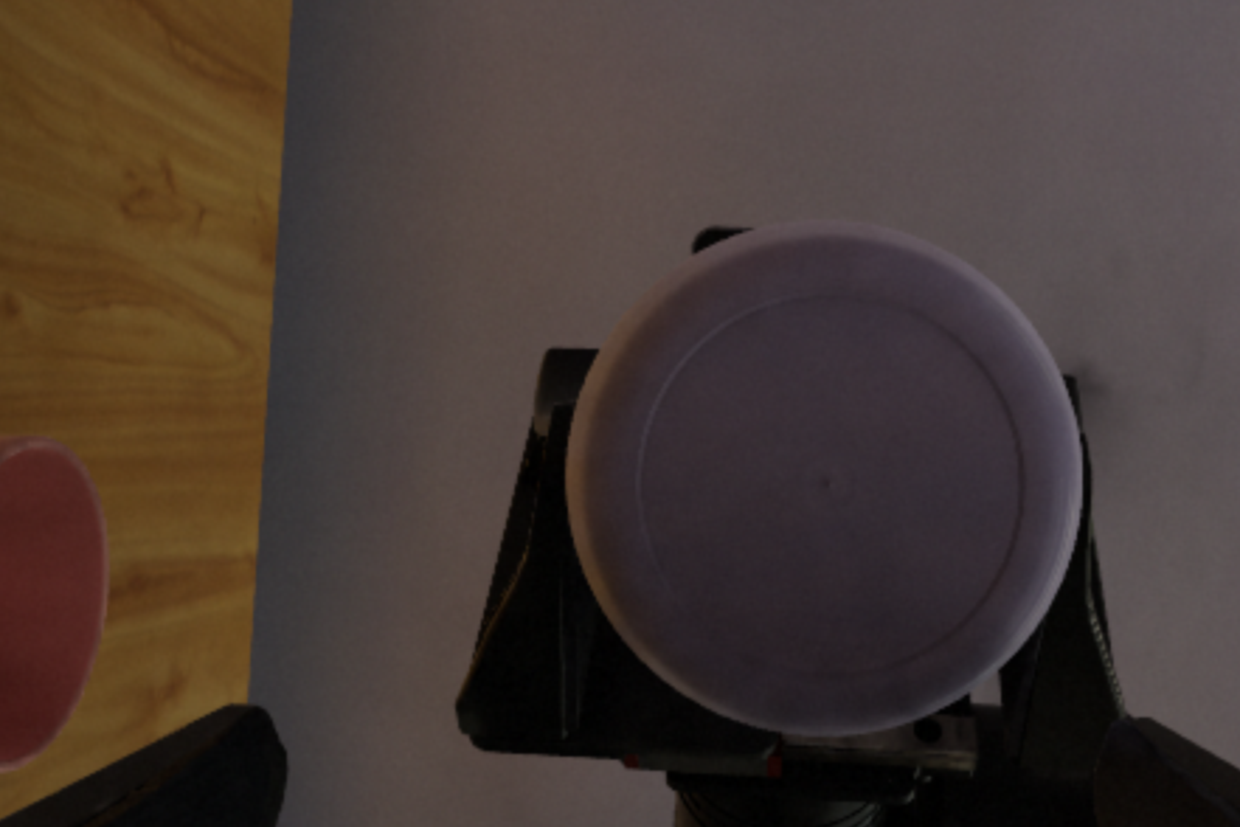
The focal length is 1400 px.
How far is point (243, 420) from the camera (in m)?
0.739
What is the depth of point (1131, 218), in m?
0.830
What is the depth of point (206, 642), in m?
0.709
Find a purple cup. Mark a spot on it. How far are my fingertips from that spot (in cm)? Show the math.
Where the fingertips would meet: pixel (689, 701), depth: about 14.0 cm
Purple cup: pixel (746, 490), depth: about 14.9 cm
Ahead = object depth - fingertip depth = 14.9 - 14.0 = 0.9 cm
Right of the fingertips: about 0.6 cm
Down from the fingertips: about -2.1 cm
Total distance = sqrt(ahead^2 + right^2 + down^2) = sqrt(0.9^2 + 0.6^2 + (-2.1)^2) = 2.4 cm
